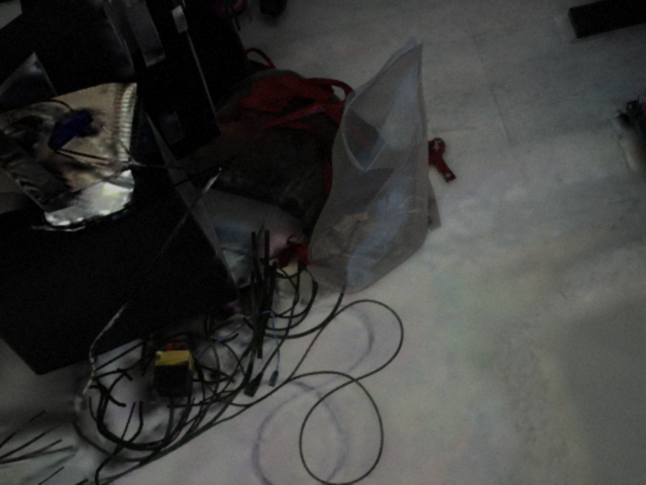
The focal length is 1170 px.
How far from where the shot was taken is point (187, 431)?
7.583ft

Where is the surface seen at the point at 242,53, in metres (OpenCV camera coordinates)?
(-0.177, -0.418, 2.592)

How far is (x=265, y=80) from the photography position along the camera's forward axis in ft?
8.14

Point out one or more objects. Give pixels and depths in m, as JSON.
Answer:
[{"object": "stop switch", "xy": [178, 381], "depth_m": 2.307}]

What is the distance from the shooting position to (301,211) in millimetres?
2432

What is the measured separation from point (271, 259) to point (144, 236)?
0.43m

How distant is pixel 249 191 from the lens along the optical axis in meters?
2.46

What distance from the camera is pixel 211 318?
94.05 inches

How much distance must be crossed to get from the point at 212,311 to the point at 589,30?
1044 millimetres

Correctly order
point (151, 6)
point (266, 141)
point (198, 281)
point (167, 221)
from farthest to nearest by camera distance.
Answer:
point (151, 6) > point (266, 141) > point (198, 281) > point (167, 221)

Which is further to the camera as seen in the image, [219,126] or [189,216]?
[219,126]

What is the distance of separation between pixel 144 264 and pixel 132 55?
0.40 metres

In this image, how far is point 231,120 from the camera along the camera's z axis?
2.48 m

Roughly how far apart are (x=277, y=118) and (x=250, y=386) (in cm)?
55.4

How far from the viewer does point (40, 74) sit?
205.6cm

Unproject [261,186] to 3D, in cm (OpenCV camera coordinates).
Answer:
(-12.6, -11.6, 242.4)

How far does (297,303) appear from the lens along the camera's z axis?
7.929 ft

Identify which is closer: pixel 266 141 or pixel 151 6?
pixel 266 141
